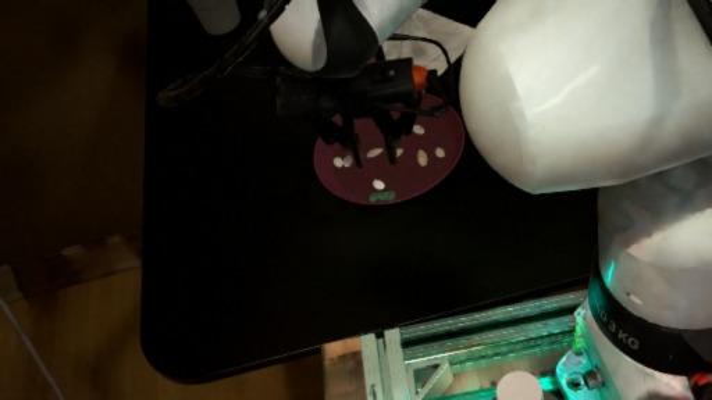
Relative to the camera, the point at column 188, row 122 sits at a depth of 115.2cm.
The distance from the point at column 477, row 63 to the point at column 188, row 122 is 80.4cm.
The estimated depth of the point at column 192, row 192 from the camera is 106.5cm.
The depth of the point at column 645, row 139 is 38.6cm.
